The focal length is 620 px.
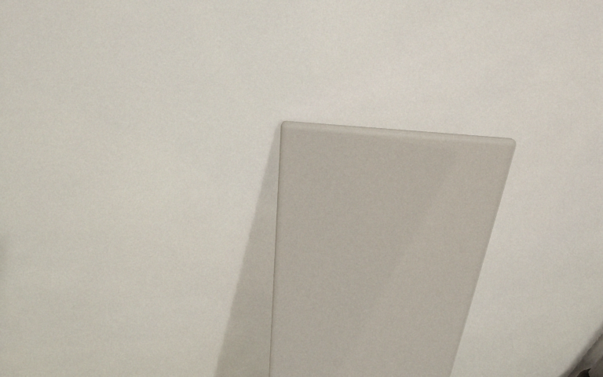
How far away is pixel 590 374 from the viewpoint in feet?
0.764

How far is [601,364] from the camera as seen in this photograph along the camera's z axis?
0.224 m

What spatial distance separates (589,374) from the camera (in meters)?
0.234

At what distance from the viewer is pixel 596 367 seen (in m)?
0.228

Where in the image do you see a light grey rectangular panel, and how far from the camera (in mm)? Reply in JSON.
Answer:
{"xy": [394, 206], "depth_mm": 108}
